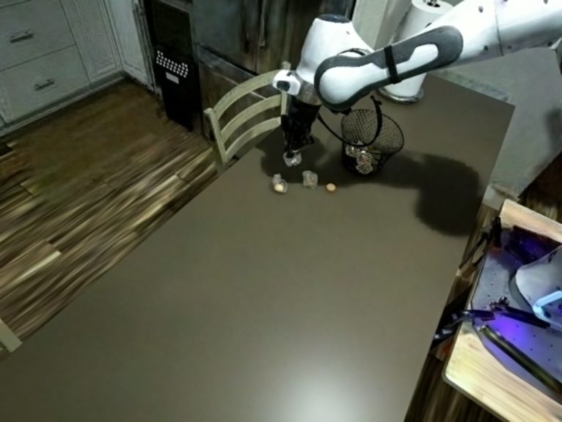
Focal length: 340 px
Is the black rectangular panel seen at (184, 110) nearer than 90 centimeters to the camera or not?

no

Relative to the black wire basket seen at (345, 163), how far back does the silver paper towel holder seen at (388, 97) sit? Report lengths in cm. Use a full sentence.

The difference in camera distance, the silver paper towel holder seen at (388, 97) minus the black wire basket seen at (345, 163), is 25.2 centimeters.

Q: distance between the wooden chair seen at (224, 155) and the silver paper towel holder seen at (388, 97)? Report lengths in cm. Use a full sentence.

The distance from the wooden chair seen at (224, 155) to the silver paper towel holder seen at (388, 97) is 63.2 centimeters.

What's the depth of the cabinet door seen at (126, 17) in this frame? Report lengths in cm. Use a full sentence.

The camera's distance to the cabinet door seen at (126, 17) comes out to 222.5 centimeters.

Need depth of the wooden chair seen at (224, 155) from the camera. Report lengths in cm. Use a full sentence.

From the look of it, the wooden chair seen at (224, 155) is 119.0 centimeters from the camera.

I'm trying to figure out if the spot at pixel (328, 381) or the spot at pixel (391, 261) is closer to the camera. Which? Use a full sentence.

Of the spot at pixel (328, 381) and the spot at pixel (391, 261), the one in front from the camera's view is the spot at pixel (328, 381).

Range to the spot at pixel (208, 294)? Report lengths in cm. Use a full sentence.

The spot at pixel (208, 294) appears at a camera distance of 70.8 centimeters.

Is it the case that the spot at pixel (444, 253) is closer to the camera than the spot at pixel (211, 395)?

no

